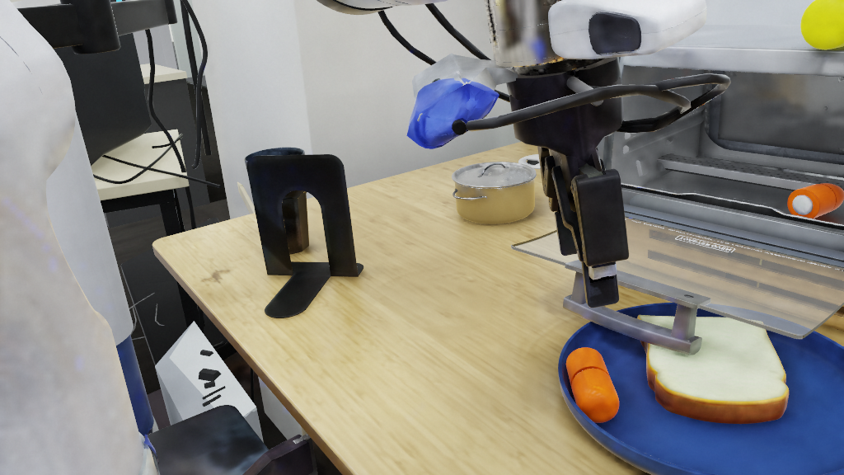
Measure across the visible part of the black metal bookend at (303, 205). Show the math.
Actual size ≈ 16.4 cm
Opposite edges: (297, 155), (314, 296)
Size in the image = √((314 − 297)² + (296 − 155)²) = 142 px
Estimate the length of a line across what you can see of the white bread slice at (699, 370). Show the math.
Actual size ≈ 10.6 cm
Opposite edges: (646, 370), (784, 370)
Size in the image = 784 − 646 = 138 px
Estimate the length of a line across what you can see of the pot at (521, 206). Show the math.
Actual size ≈ 11.3 cm
Opposite edges: (455, 203), (534, 197)
Size in the image = √((534 − 455)² + (203 − 197)²) = 79 px
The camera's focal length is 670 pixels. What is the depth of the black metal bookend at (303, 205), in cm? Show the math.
Distance = focal length × actual size / size in the image = 670 × 16.4 / 142 = 77.4 cm
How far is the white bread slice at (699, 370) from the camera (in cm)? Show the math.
Distance = focal length × actual size / size in the image = 670 × 10.6 / 138 = 51.5 cm
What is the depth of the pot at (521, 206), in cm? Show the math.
Distance = focal length × actual size / size in the image = 670 × 11.3 / 79 = 95.8 cm
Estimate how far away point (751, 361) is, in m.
0.547
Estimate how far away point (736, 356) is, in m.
0.555
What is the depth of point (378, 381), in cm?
60.5
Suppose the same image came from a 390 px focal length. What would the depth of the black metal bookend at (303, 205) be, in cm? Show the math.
Distance = focal length × actual size / size in the image = 390 × 16.4 / 142 = 45.0 cm
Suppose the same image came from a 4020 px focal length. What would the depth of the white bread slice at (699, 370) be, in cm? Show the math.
Distance = focal length × actual size / size in the image = 4020 × 10.6 / 138 = 308.8 cm
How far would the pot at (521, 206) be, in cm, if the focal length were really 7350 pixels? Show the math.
Distance = focal length × actual size / size in the image = 7350 × 11.3 / 79 = 1051.3 cm
